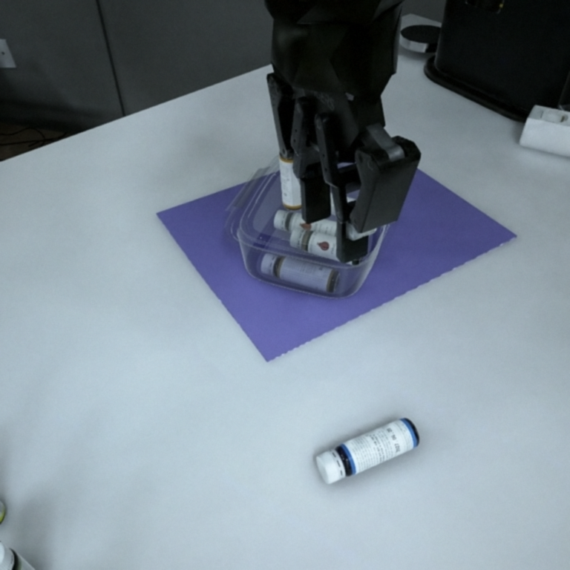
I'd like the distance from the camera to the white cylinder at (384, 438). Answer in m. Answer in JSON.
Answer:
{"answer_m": 0.393}
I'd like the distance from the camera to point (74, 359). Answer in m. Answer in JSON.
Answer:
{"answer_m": 0.479}
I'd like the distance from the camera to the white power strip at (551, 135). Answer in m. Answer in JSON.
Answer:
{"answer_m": 0.703}
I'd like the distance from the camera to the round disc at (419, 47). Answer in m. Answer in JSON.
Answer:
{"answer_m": 0.919}
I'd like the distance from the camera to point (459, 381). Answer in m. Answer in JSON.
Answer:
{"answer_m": 0.457}
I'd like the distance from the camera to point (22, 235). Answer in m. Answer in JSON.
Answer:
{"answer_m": 0.607}
